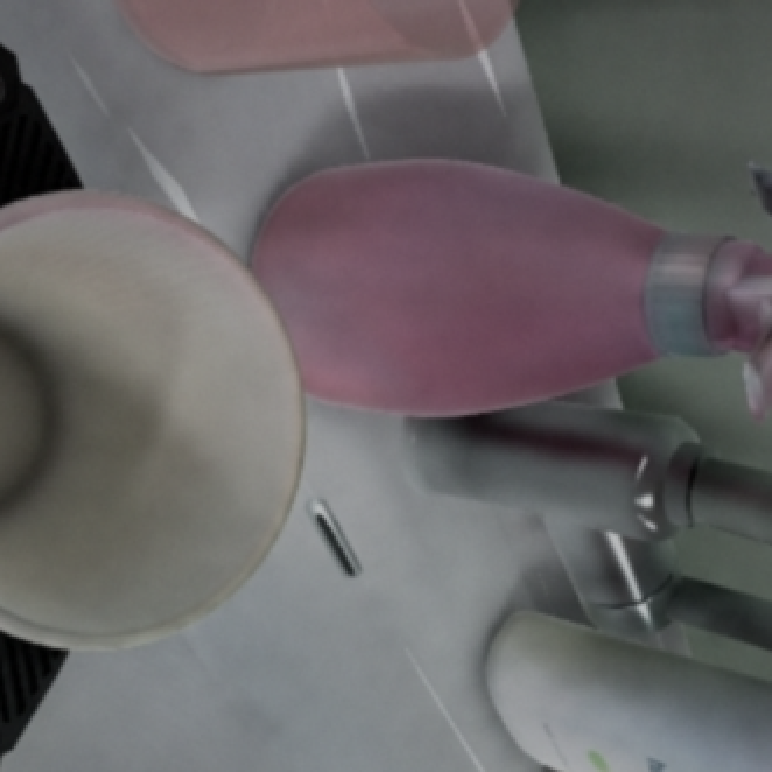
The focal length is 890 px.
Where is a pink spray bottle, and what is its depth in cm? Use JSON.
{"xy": [358, 311], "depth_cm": 25.3}
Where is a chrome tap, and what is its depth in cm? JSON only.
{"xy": [535, 462], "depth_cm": 31.5}
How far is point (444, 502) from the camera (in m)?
0.379
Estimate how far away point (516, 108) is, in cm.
30.5
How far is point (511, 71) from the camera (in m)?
0.299
